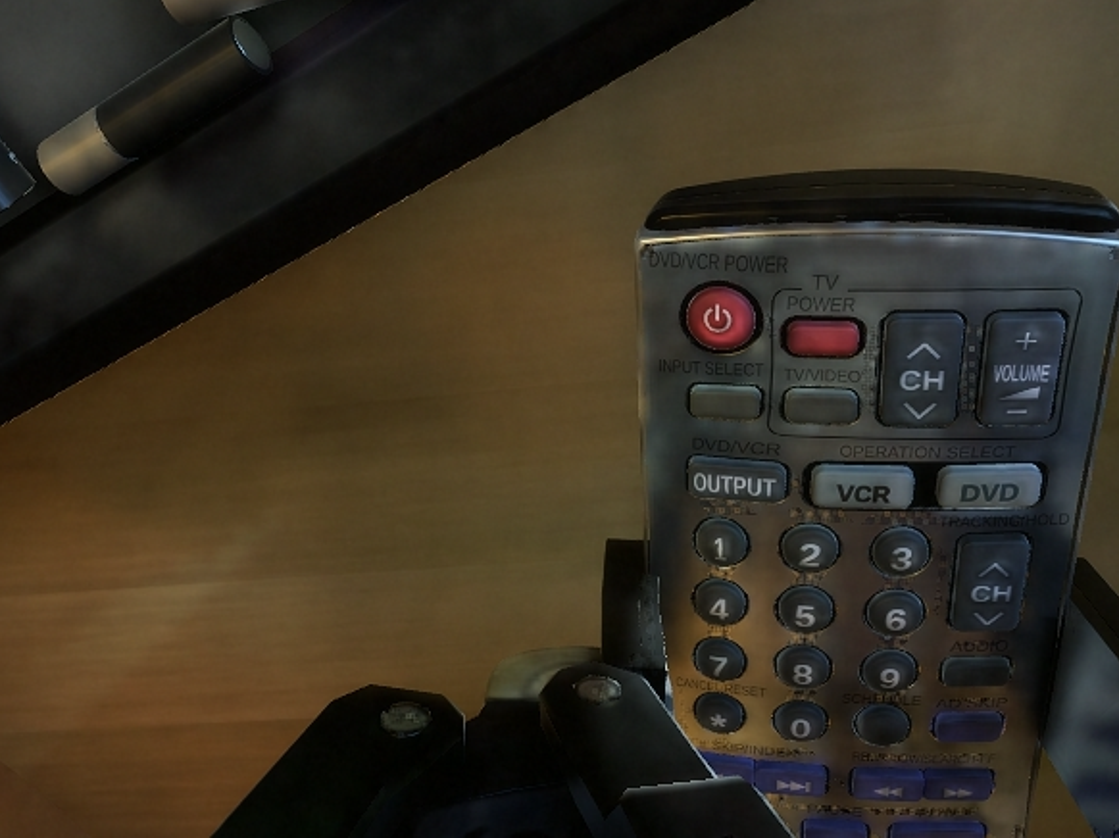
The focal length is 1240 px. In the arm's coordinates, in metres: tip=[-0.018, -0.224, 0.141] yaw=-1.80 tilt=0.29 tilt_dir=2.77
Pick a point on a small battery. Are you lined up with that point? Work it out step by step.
Small battery: pixel (200, 79)
Where the gripper would land: (795, 359)
Gap right in the picture ≈ -0.097 m
Gap up in the picture ≈ 0.055 m
Picture right, in the arm's axes = (cos(yaw), sin(yaw)) = (cos(-1.80), sin(-1.80)) = (-0.227, -0.974)
Picture up, in the arm's axes = (-sin(yaw), cos(yaw)) = (0.974, -0.227)
Move = gap right · picture right + gap up · picture up = -0.097 · (-0.227, -0.974) + 0.055 · (0.974, -0.227) = (0.076, 0.082) m
Goal = tip + move = (-0.018, -0.224) + (0.076, 0.082) = (0.058, -0.142) m
Distance to move = √(0.076² + 0.082²) = 0.112 m
Lined up (within 0.02 m)? 0.112 ≥ 0.02, so no
